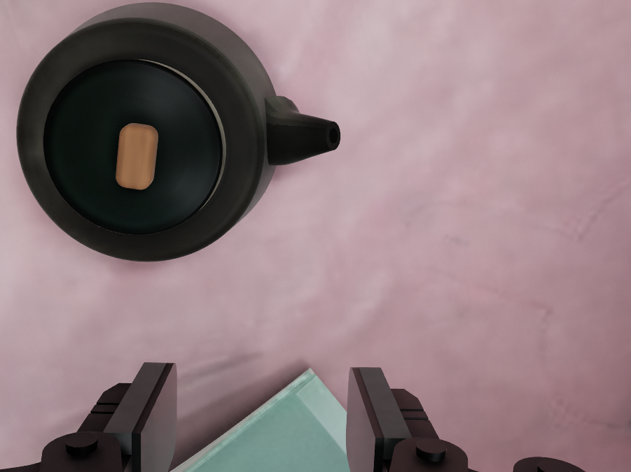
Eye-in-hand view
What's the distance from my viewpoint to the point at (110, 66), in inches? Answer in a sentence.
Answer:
The camera sees the point at (110, 66) at a depth of 8.5 inches.
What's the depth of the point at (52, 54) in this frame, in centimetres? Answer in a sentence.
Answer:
The camera sees the point at (52, 54) at a depth of 21.9 centimetres.
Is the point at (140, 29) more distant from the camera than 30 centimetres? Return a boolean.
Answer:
False
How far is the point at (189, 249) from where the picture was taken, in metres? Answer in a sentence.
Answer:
The depth of the point at (189, 249) is 0.241 metres.
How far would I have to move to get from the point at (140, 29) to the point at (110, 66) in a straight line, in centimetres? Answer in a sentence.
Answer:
The actual distance between the point at (140, 29) and the point at (110, 66) is close to 1.6 centimetres.
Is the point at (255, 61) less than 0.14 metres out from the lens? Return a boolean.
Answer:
False
